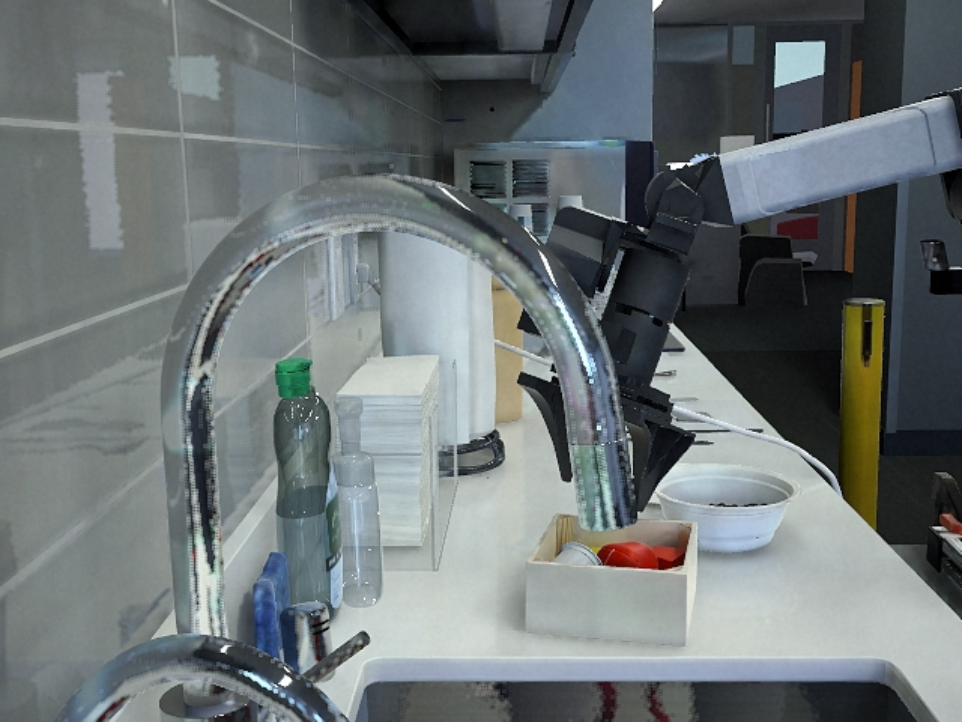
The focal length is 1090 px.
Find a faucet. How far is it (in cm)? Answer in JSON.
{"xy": [538, 286], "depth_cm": 48.5}
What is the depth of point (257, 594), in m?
0.81
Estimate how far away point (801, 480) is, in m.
1.33
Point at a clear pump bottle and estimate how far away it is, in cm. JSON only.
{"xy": [367, 566], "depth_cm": 95.6}
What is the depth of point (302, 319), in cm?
115.4
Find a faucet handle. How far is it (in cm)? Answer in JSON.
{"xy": [352, 647], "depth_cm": 65.6}
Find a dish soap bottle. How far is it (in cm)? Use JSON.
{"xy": [293, 438], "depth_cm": 89.0}
